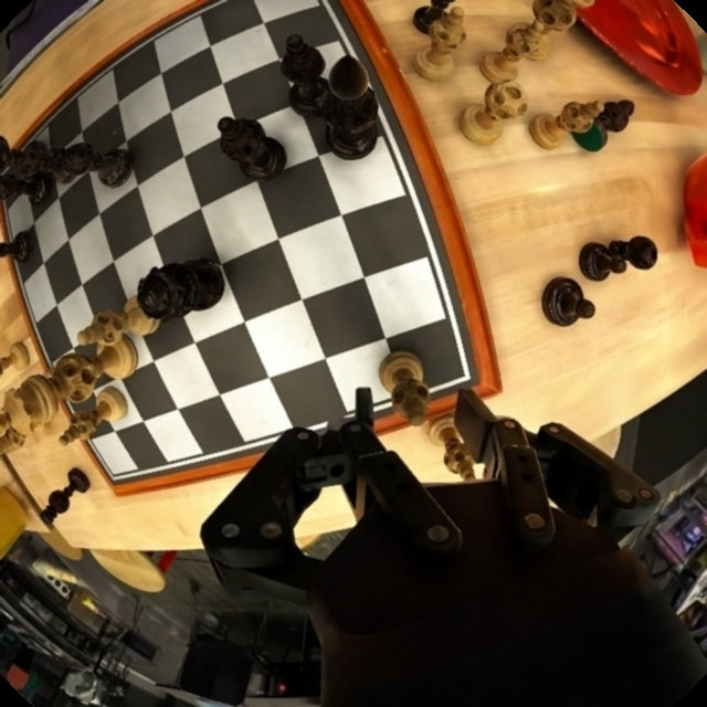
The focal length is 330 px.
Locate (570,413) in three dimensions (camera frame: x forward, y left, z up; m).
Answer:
(0.244, -0.192, -0.053)

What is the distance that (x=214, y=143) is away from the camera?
0.534 ft

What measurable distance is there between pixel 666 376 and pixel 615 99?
0.908ft

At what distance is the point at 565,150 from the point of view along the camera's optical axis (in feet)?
0.585

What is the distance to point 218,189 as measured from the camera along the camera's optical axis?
172 mm

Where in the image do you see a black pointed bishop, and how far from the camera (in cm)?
(348,122), 11.8 cm

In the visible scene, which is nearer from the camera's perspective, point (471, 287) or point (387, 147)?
point (387, 147)

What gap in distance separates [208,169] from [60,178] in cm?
13.3

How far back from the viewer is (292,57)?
0.104 m

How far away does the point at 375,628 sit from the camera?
0.047 m

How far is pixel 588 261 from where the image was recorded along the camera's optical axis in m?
0.194

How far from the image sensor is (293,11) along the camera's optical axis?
0.433ft

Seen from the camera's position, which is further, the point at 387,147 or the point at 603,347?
the point at 603,347

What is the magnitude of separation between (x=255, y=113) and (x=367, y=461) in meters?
0.201

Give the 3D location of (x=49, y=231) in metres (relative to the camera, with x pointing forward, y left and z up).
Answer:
(0.172, 0.247, 0.099)

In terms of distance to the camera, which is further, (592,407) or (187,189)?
(592,407)

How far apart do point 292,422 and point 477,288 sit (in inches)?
6.00

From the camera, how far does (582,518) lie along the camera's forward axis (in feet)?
0.291
